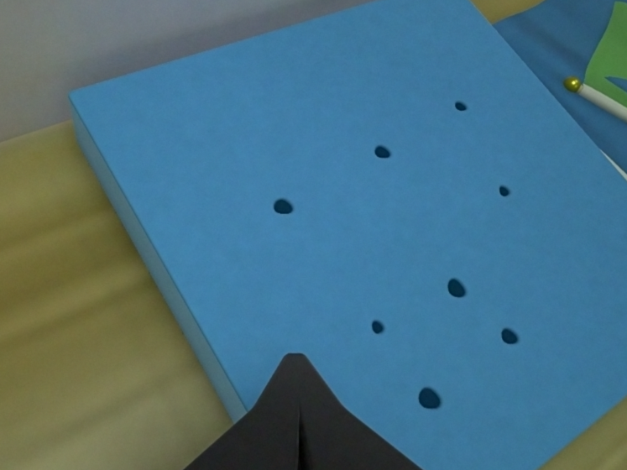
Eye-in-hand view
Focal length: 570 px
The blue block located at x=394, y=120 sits 24 cm from the camera.
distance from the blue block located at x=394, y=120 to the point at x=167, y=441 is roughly 15 cm
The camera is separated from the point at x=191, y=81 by 22 cm.
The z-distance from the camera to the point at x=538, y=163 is 25 cm.
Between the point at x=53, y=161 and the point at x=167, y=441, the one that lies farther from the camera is the point at x=53, y=161.
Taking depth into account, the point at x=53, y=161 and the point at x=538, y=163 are 20 cm apart.
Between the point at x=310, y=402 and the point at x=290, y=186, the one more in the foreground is the point at x=310, y=402.
